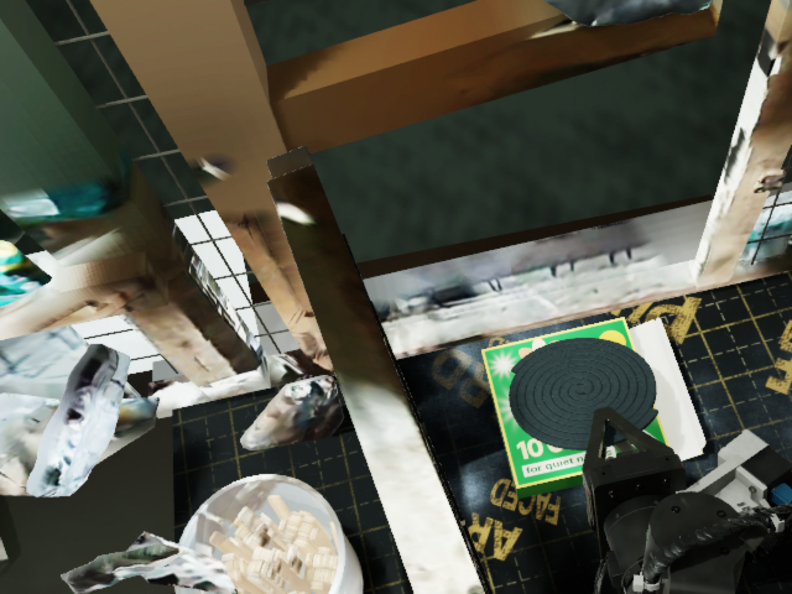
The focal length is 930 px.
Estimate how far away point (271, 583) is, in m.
0.728
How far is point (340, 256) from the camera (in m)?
0.532
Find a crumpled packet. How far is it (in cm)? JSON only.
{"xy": [102, 571], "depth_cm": 49.6}
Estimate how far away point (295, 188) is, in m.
0.560
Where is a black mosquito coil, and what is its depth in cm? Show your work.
Location: (606, 379)
Endpoints: (513, 415), (650, 367)
Apparent size = √((650 − 513)² + (415 − 367)²) = 145 px
Actual size ≈ 12.5 cm
Distance from the camera = focal length × actual size ÷ apparent size = 930 × 12.5 ÷ 145 = 80.2 cm
